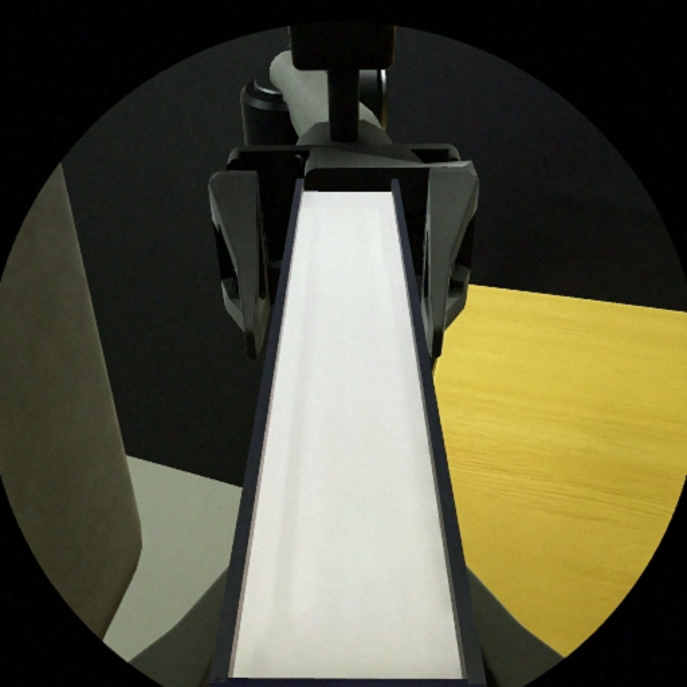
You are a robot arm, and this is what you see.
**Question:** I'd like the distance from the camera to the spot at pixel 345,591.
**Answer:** Around 9.2 cm.

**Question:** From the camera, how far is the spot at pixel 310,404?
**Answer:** Approximately 12.5 cm.

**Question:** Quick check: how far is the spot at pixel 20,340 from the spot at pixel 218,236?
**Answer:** About 17.7 cm.

